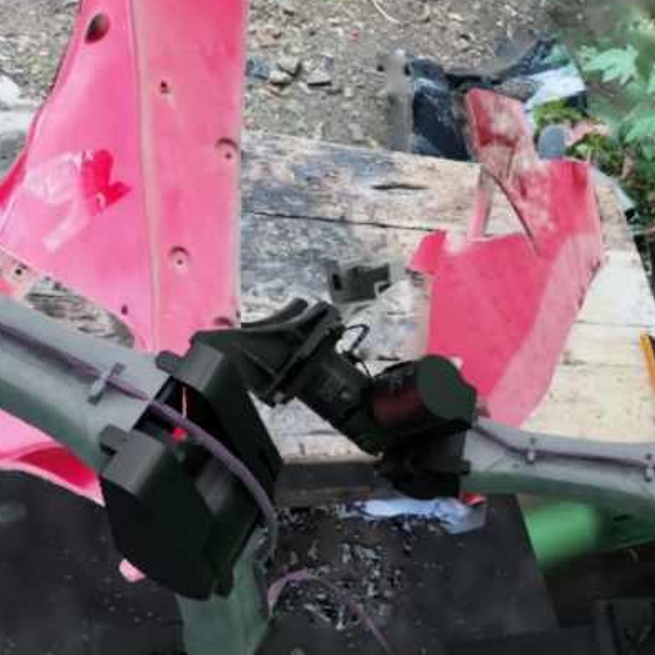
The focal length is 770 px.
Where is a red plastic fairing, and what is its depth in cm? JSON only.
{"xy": [506, 318], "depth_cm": 100.0}
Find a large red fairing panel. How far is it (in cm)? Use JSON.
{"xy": [157, 243], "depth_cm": 66.7}
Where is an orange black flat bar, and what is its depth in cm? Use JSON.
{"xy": [654, 356], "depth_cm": 114.8}
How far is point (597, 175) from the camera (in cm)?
174.0
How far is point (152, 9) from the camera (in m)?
0.641
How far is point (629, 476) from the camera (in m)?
0.662
